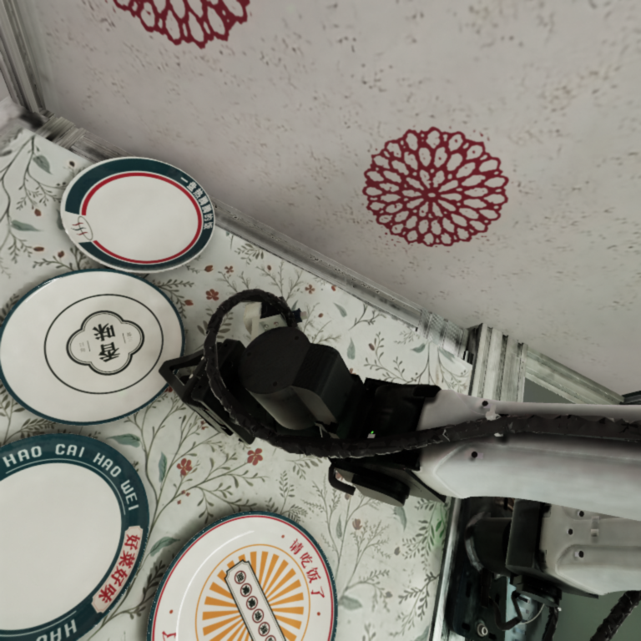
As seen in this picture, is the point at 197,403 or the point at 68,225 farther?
the point at 68,225

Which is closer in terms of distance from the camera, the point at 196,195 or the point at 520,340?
the point at 196,195

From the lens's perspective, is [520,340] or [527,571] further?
[520,340]

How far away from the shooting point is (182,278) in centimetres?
51.1

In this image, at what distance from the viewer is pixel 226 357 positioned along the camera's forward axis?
35.8cm

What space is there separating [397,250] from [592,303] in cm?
27.4

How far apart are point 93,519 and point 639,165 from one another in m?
0.622

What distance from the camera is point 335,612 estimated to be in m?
0.402

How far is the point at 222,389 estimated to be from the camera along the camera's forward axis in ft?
0.938

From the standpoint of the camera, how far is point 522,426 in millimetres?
220

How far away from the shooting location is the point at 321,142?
1.576ft

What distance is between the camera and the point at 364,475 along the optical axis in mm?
292

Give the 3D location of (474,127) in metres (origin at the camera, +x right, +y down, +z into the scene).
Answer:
(0.157, -0.197, 0.406)

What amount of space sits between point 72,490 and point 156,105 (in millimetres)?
460

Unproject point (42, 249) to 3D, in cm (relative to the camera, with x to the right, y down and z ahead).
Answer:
(-32.7, -8.4, 46.9)

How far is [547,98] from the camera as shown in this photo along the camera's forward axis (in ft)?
1.190

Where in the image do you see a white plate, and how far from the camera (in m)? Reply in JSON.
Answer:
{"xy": [68, 366], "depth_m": 0.423}

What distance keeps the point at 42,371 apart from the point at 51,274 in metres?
0.119
